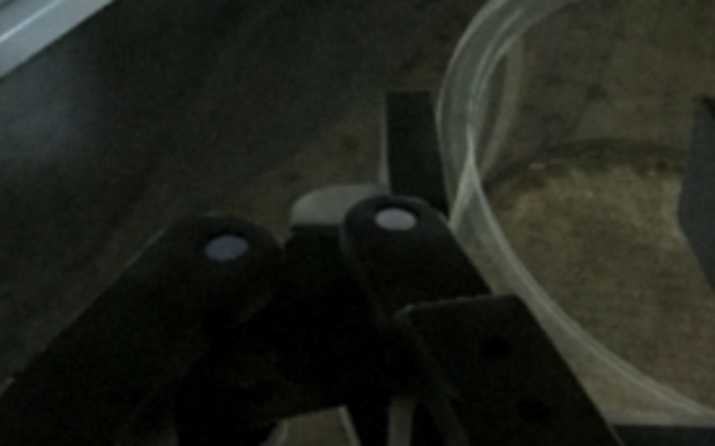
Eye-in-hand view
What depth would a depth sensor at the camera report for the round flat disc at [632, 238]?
306 millimeters.
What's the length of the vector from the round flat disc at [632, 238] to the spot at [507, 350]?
215 millimeters.
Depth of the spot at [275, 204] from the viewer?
308 millimeters.
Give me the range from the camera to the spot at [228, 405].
125 millimeters.
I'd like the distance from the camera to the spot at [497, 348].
100 millimeters.
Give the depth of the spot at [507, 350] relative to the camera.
99 millimeters.
